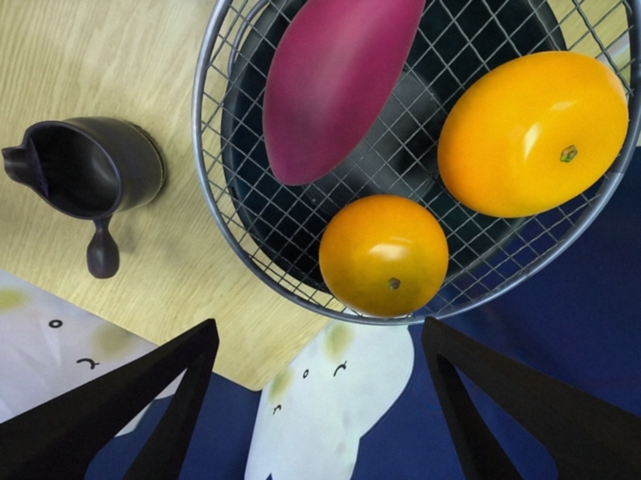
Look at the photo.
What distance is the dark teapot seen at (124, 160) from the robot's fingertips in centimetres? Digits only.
28.1
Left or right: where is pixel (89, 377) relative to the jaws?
left
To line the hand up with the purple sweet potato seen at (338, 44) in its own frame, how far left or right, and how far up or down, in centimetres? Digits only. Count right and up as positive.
+0.7, +11.0
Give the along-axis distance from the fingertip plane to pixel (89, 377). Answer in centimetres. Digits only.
17.6
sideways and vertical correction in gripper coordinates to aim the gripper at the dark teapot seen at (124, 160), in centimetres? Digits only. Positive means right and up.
-20.1, +4.9
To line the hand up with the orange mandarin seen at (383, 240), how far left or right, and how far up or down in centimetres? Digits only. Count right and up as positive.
+3.1, +2.9
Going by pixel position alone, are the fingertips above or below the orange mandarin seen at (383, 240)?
below
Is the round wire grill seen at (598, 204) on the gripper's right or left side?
right
